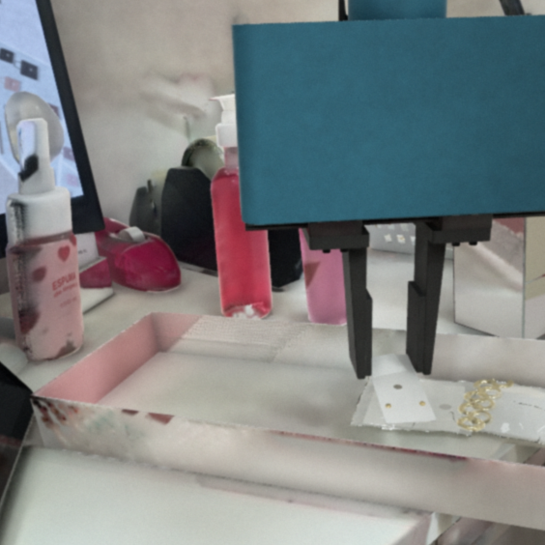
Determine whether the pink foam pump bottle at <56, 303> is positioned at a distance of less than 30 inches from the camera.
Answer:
yes
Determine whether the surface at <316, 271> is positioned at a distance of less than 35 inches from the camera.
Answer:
yes
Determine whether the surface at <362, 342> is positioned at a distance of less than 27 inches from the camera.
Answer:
yes
